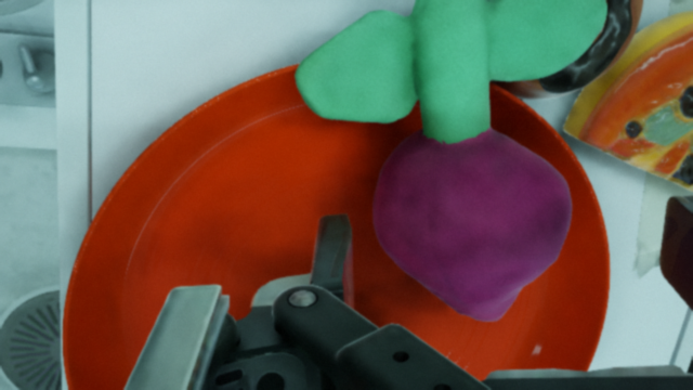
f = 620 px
1. Lining up with the point at (75, 132) — what's the left/right and up/down move for the gripper?
12.0 centimeters to the left / 1.9 centimeters up.
2. sideways and vertical correction to aim the gripper at the point at (252, 249)?
7.3 centimeters to the left / 2.4 centimeters down.
3. How do I get my jaws over to the point at (623, 314)? Need all three directions.
7.1 centimeters to the right / 7.3 centimeters down / 6.7 centimeters forward.
4. The point at (252, 249): how far in front of the fingers, along the direction the hand points?
About 2.6 centimeters.
